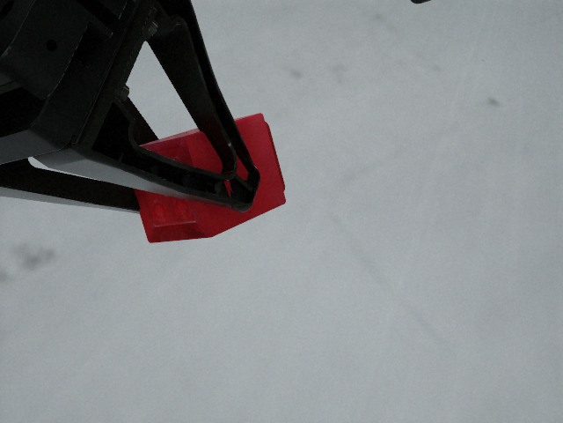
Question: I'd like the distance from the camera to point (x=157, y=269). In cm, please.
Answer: 45.2

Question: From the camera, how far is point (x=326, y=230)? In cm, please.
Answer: 48.0

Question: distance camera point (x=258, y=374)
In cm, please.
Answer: 41.6

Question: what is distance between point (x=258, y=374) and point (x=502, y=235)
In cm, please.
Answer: 18.3

